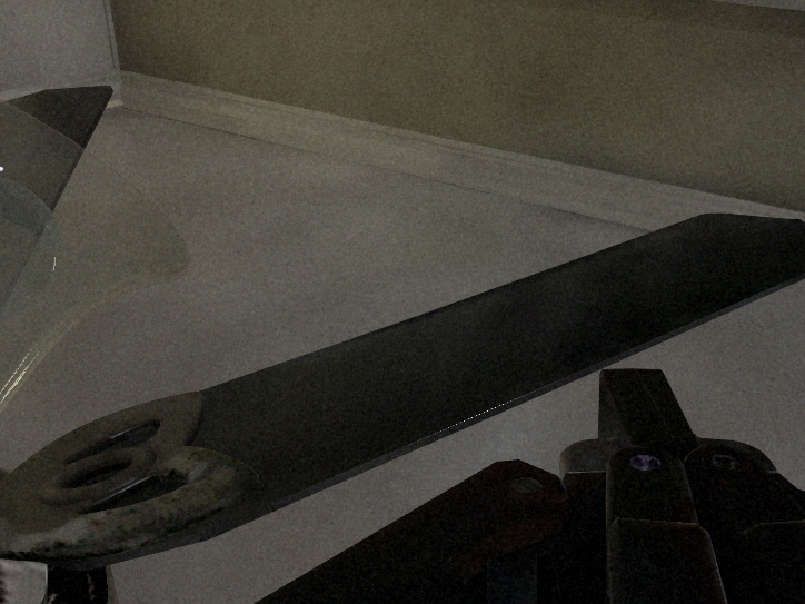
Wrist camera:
In the wrist camera view, aligning the jaws with the ceiling fan blades @ (196,463) takes a move of 16.6 cm to the left and 10.7 cm down.
The lateral offset of the spot at (128,471) from the gripper fingertips is 19.4 cm to the left.
The gripper's vertical error to the spot at (128,471), expressed in its own frame, is 10.8 cm down.
The side of the gripper that the spot at (495,295) is on is the left.
The ceiling fan blades @ (196,463) lies ahead of the gripper tips, along the gripper axis, by 17.8 cm.
